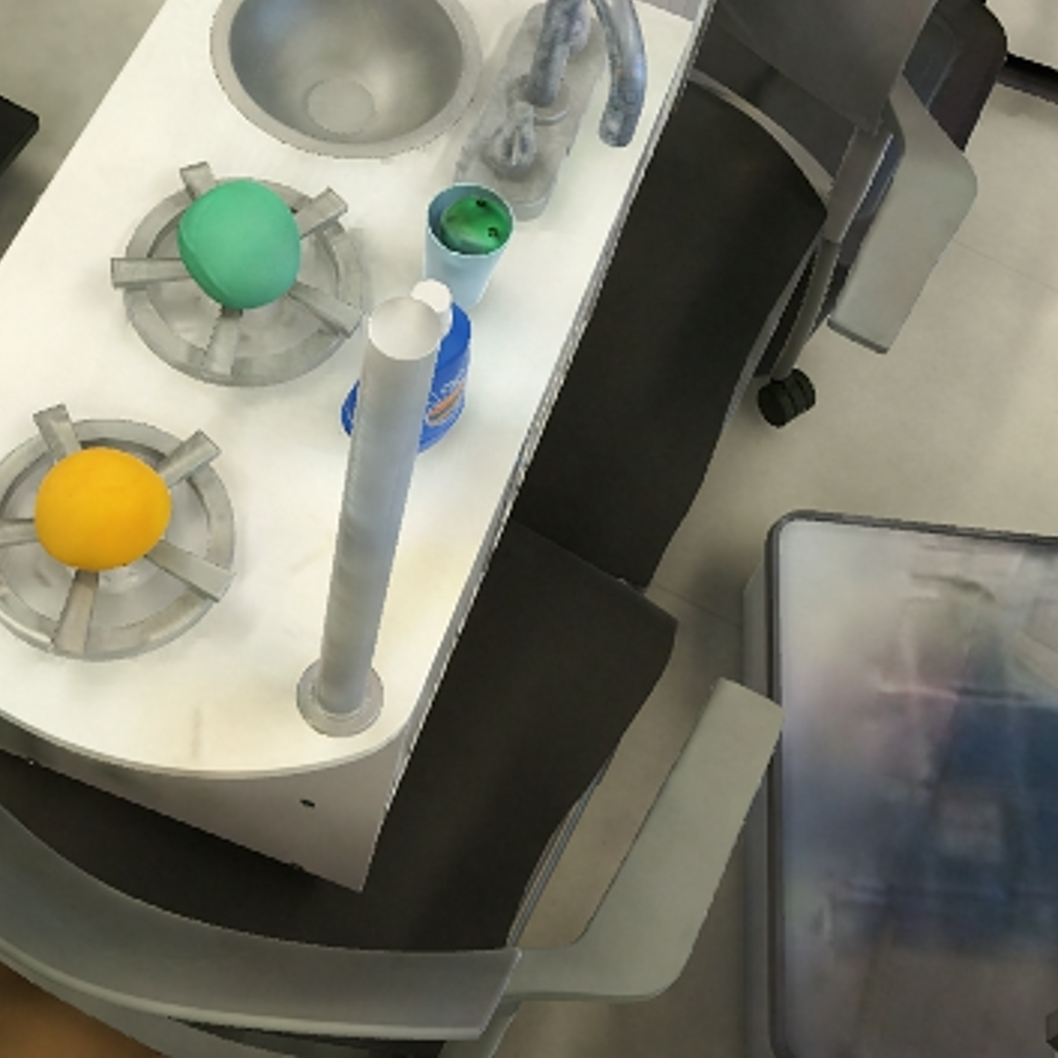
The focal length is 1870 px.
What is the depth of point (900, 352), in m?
2.180
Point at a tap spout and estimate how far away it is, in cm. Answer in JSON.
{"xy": [552, 34], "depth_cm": 105.8}
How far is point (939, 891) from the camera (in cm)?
172.2
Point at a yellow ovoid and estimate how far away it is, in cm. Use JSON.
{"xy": [91, 505], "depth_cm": 88.9}
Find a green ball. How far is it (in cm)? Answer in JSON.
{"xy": [241, 223], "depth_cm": 97.9}
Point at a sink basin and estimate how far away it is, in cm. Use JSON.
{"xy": [364, 31], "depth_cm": 119.7}
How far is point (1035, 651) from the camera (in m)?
1.862
